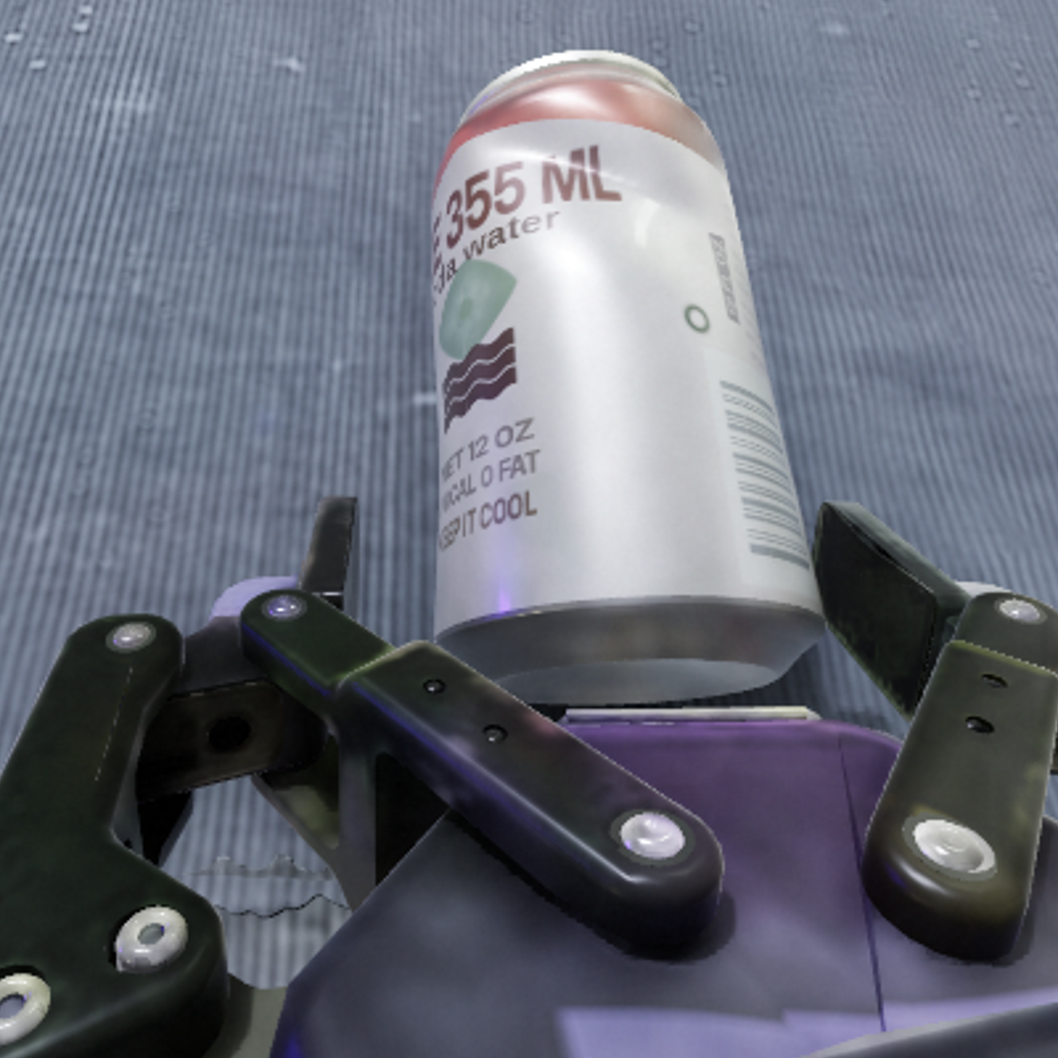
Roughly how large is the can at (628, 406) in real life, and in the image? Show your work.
Physical size ~ 12.7 cm
Endpoints: (626, 55), (631, 703)
Size in pixels = sqrt((631 - 626)**2 + (703 - 55)**2) = 648 px
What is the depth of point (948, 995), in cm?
6.5
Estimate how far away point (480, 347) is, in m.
0.148
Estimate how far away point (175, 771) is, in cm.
10.6
